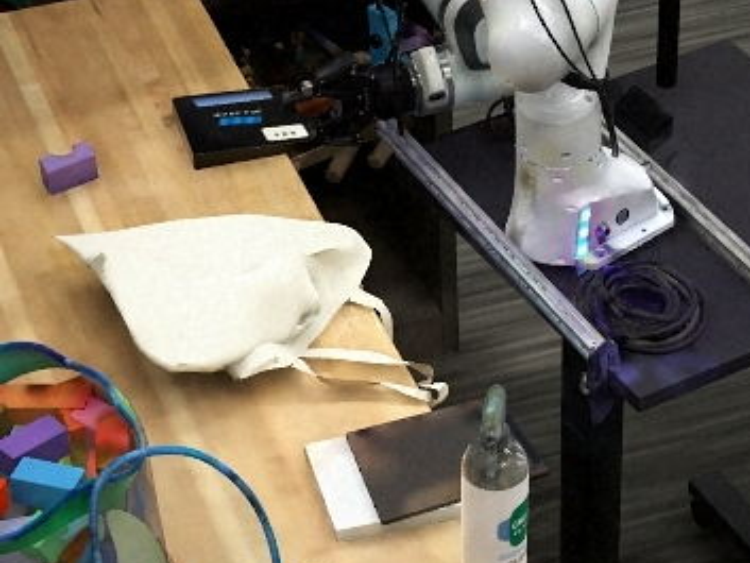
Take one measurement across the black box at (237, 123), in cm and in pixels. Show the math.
Real size ≈ 16.4 cm
Edge pixels: (180, 134), (299, 113)
Apparent size = √((299 - 180)² + (134 - 113)²) = 121 px
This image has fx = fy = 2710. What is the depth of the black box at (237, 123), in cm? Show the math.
Distance = focal length × real size / apparent size = 2710 × 16.4 / 121 = 367.3 cm
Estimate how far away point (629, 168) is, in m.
3.514
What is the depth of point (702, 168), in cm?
368.1
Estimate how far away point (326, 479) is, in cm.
301.1
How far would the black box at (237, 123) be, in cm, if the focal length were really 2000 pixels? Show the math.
Distance = focal length × real size / apparent size = 2000 × 16.4 / 121 = 271.1 cm
